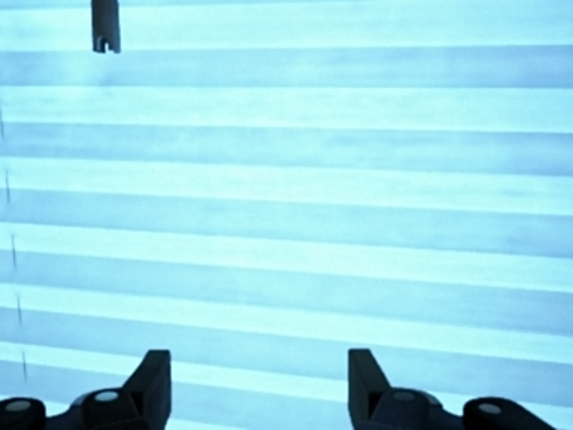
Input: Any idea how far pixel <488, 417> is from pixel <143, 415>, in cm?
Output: about 8.3 cm
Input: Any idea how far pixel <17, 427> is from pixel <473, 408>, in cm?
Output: about 10.1 cm
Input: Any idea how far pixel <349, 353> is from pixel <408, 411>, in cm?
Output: about 4.7 cm
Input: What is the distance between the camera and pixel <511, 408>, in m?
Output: about 0.120 m
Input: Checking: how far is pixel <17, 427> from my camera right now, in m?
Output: about 0.109 m
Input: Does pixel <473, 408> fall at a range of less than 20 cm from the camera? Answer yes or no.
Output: yes
